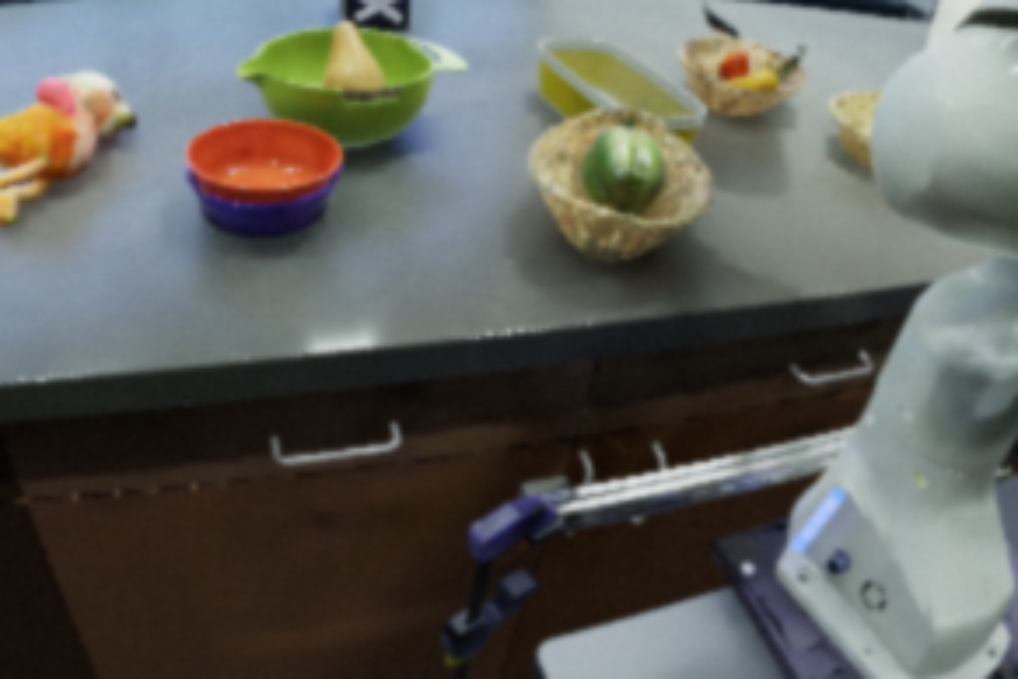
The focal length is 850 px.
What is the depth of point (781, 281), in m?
0.727
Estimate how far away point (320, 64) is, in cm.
94.3
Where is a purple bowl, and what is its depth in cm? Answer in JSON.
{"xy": [211, 208], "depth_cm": 70.6}
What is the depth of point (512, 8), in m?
1.338
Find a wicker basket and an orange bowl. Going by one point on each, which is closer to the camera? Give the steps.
Wicker basket: at (634, 236), depth ≈ 68.4 cm
Orange bowl: at (271, 173), depth ≈ 79.1 cm
Compare the depths: 68.4 < 79.1
Answer: wicker basket
